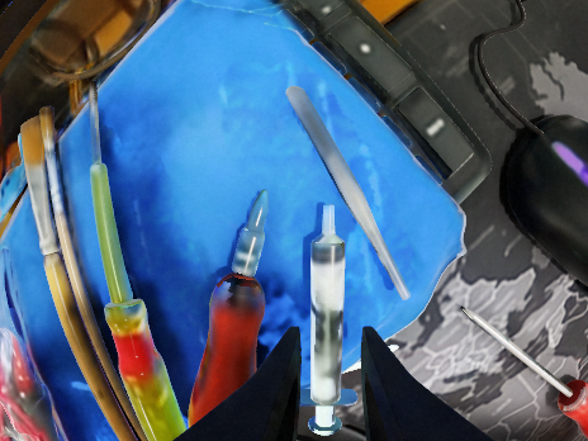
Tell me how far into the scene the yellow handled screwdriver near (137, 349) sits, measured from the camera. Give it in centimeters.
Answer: 11 cm
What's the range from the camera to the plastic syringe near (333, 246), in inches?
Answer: 4 in
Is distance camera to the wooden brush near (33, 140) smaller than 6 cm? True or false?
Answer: false
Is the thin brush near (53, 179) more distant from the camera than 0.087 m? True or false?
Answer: true
